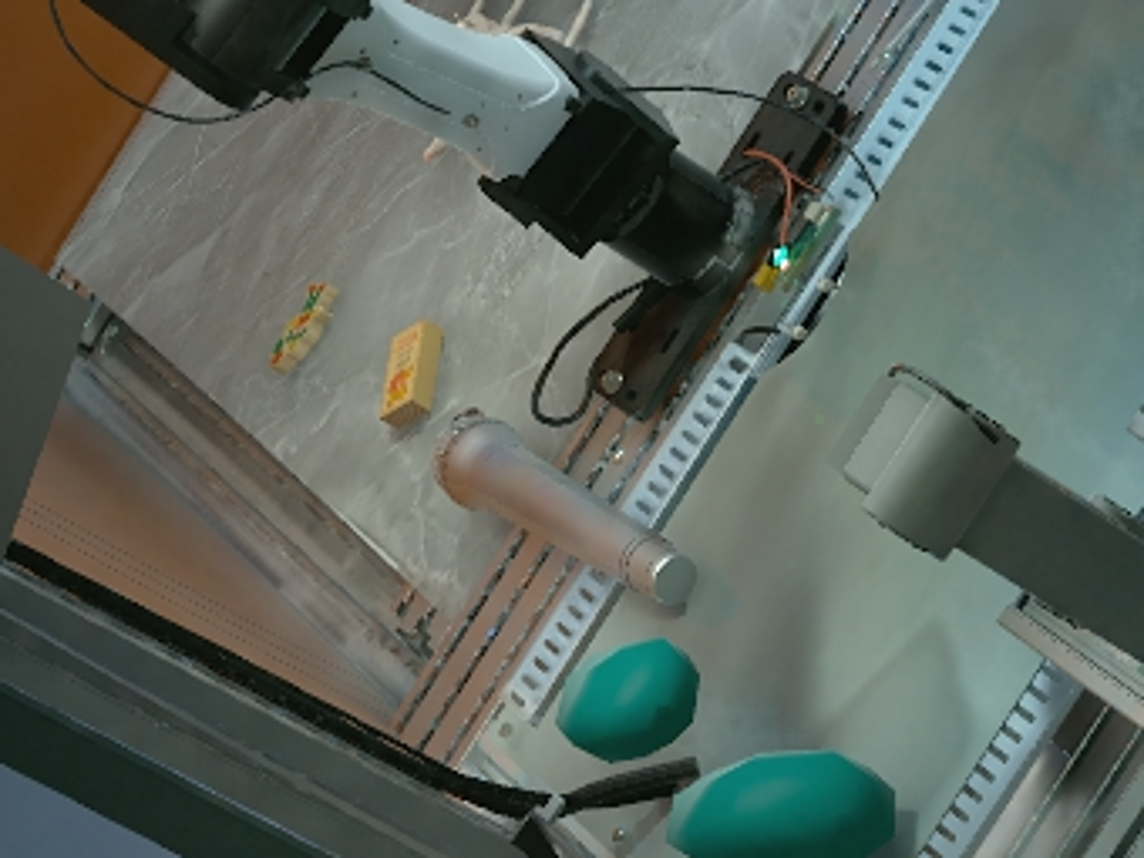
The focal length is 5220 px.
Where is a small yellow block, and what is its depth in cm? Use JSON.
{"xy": [405, 385], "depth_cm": 296.2}
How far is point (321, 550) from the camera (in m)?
3.083
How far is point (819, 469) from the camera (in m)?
2.629
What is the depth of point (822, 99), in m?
2.755
